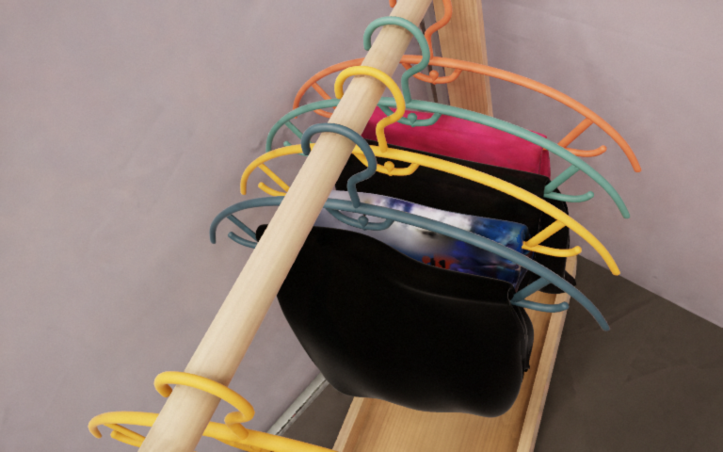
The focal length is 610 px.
What distance is the black garment near column 361, row 317 from the camera at (millimetres)?
=> Around 584 millimeters
What distance is the empty yellow hanger near column 273, row 443 from the camera at (millimetres)?
=> Around 384 millimeters
What distance is the teal hanger near column 425, row 58 from the camera at (millimetres)?
=> Around 504 millimeters
What distance is the dark blue hanger near column 450, row 229 from the camera at (millimetres)?
=> Around 467 millimeters
